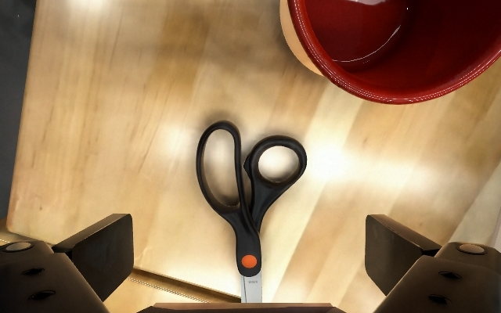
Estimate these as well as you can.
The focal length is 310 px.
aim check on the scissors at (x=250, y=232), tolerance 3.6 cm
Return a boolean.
true
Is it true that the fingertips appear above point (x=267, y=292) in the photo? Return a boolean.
True.
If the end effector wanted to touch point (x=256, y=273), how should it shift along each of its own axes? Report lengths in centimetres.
Move 0.5 cm right, 5.8 cm down and 9.0 cm forward.
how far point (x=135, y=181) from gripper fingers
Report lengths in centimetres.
11.8 cm in a straight line.
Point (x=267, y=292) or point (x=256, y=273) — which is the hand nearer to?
That would be point (x=256, y=273).
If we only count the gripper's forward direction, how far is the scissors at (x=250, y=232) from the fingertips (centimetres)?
It's 8.1 cm.
